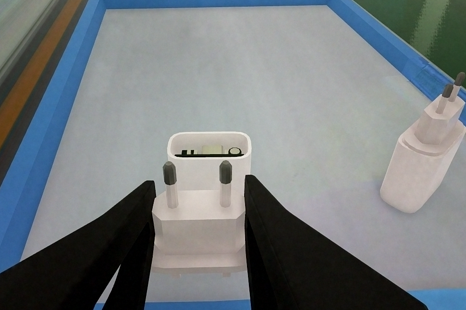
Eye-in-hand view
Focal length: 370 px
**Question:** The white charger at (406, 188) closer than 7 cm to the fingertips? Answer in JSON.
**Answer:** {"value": false}

